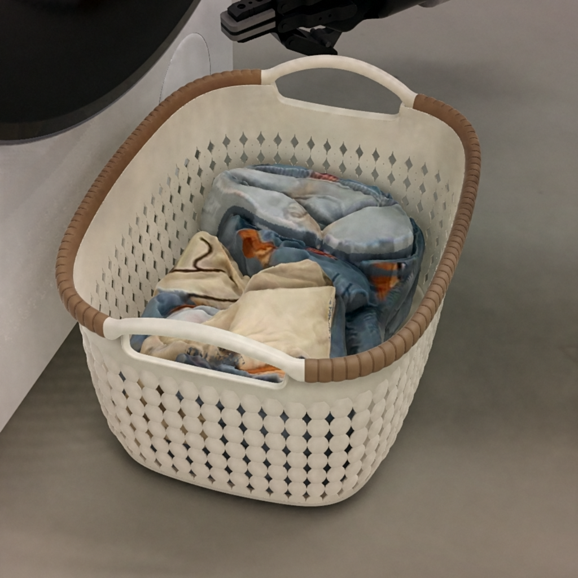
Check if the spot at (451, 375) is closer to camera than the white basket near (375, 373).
no
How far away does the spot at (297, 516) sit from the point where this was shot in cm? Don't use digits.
eighty-two centimetres
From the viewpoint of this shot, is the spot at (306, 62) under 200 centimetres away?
yes
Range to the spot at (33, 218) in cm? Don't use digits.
eighty-one centimetres
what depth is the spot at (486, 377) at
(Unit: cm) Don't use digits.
ninety-two centimetres
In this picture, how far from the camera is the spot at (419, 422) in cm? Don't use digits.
eighty-eight centimetres
